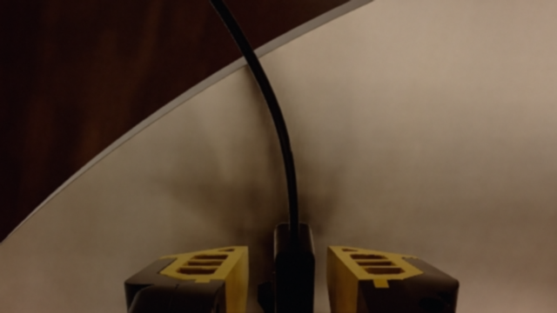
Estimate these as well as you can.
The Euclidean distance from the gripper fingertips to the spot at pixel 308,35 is 82 millimetres.
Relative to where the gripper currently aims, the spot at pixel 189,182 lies 36 millimetres left and 29 millimetres up.
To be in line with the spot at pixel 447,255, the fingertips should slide 61 millimetres right.
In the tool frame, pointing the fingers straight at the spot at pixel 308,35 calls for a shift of 7 millimetres right and 82 millimetres up.
